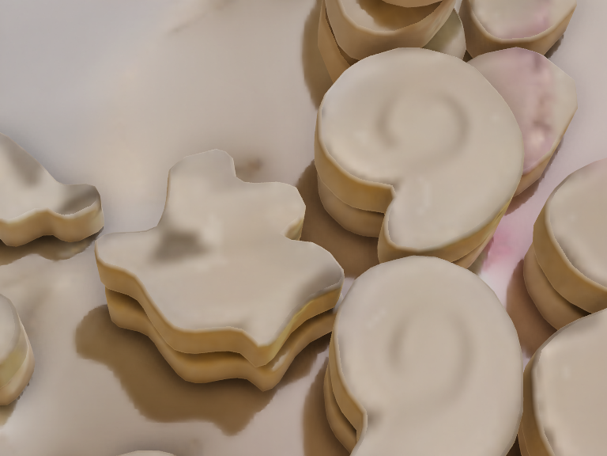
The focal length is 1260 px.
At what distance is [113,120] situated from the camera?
42.8cm

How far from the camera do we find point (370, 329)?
359 millimetres

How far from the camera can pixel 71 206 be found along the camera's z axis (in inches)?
15.43

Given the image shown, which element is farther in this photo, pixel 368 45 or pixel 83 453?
pixel 368 45

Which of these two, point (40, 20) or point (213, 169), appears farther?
point (40, 20)

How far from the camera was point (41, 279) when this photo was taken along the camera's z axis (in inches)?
15.82

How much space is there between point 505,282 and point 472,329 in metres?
0.06

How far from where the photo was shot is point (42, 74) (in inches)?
17.06

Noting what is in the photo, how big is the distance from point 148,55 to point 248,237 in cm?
10.2

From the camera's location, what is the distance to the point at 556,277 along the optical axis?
1.260 feet

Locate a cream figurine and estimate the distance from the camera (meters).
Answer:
(256, 268), 0.365 meters

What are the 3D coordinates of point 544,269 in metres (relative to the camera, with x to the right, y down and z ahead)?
(0.075, 0.013, 0.390)

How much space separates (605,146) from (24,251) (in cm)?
20.0

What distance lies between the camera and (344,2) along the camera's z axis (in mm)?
407

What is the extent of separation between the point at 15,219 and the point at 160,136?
62 millimetres

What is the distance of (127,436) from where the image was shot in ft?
1.25

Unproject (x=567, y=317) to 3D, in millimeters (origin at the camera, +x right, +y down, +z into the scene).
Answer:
(83, 28, 394)
